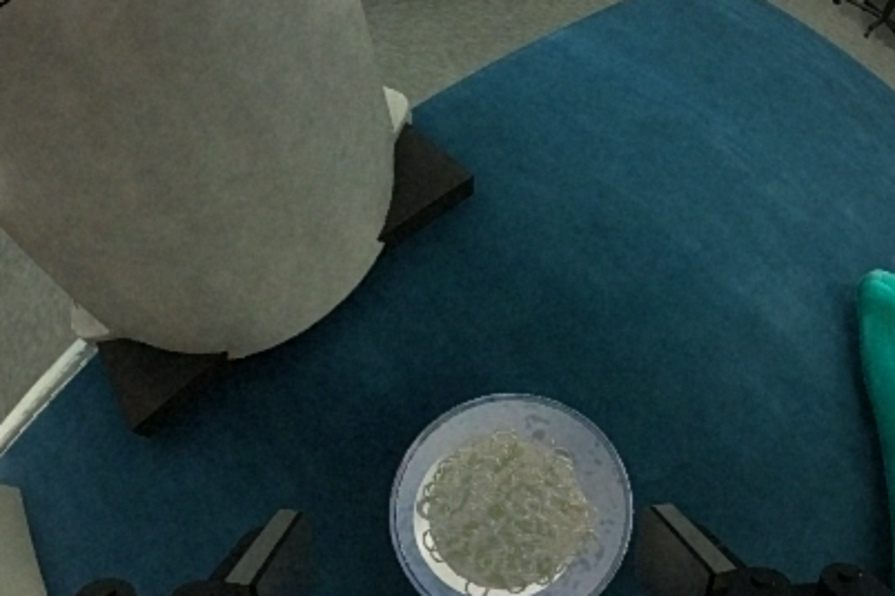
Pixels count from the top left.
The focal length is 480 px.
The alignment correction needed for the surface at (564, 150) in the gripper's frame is 4.8 cm right and 13.3 cm up.
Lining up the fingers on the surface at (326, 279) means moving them 5.1 cm left and 6.9 cm up.
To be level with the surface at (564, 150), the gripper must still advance 10.9 cm.
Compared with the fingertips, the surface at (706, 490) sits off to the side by 8.6 cm right.
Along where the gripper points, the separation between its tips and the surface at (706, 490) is 3.3 cm.
